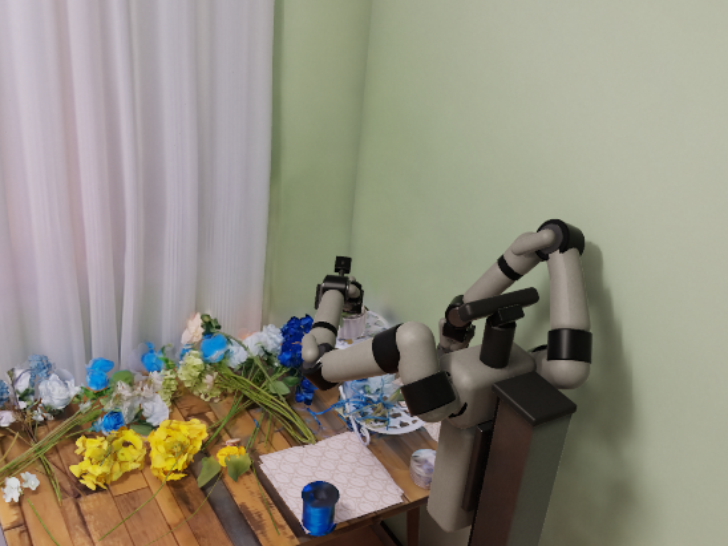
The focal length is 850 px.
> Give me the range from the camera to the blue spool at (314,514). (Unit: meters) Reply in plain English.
About 1.93 m from the camera.
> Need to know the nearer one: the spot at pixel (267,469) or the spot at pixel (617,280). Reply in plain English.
Pretty sure it's the spot at pixel (617,280).
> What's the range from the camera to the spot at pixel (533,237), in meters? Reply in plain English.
Roughly 1.73 m from the viewpoint.
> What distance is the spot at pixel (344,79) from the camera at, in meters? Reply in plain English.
Approximately 2.45 m.
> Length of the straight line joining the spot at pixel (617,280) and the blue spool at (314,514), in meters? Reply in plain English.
Straight line: 0.85 m.
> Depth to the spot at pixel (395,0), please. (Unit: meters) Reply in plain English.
Around 2.28 m.
